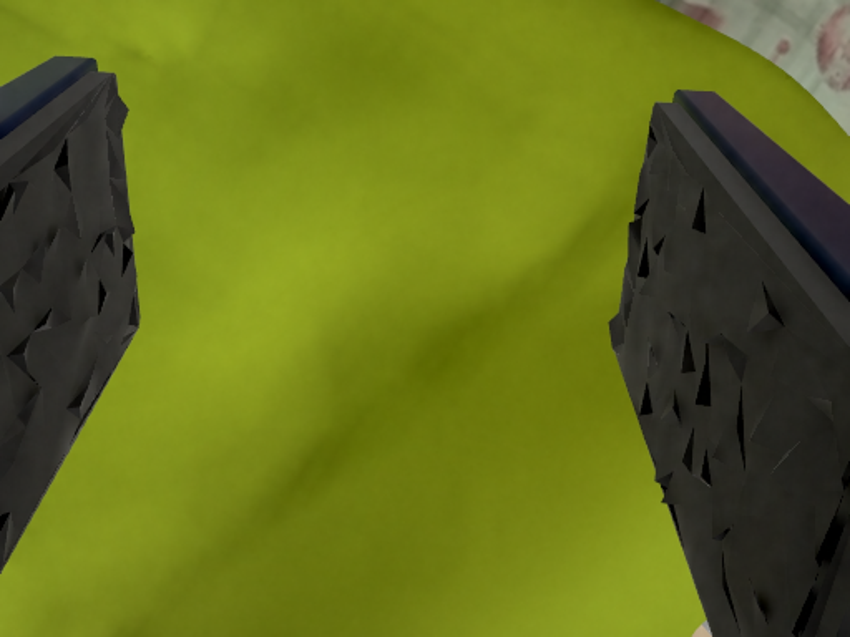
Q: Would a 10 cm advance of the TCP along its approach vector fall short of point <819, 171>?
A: Yes
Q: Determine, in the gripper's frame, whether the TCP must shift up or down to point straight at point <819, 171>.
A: Down
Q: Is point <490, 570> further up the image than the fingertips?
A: No
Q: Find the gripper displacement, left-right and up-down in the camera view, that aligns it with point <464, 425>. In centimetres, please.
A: 1.6 cm to the right and 14.4 cm down
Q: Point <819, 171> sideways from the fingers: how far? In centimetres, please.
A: 12.2 cm to the right
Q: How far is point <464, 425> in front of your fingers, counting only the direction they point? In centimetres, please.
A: Approx. 17.7 cm
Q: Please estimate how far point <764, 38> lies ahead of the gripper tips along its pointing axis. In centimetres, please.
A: Approx. 16.3 cm
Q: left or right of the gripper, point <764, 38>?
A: Right
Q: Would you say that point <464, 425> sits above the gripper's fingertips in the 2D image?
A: No
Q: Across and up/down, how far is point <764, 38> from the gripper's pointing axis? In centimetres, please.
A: 9.0 cm to the right and 1.7 cm down
